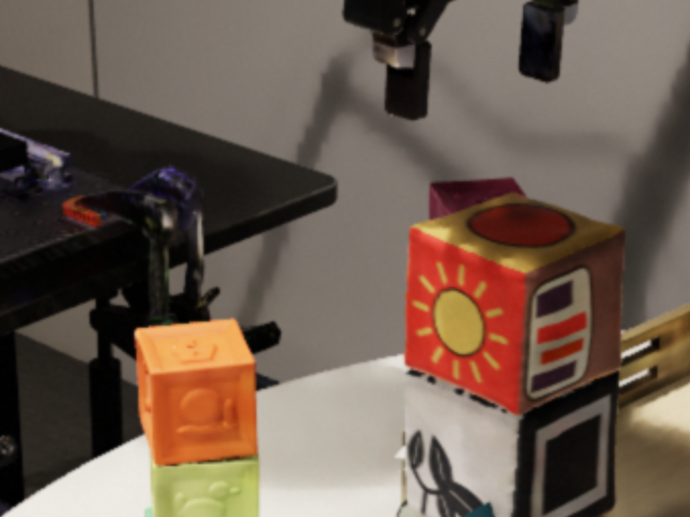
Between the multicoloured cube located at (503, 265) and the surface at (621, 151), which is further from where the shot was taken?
The surface at (621, 151)
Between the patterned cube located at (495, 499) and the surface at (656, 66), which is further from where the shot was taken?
The surface at (656, 66)
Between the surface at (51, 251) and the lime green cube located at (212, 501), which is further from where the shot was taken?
The surface at (51, 251)
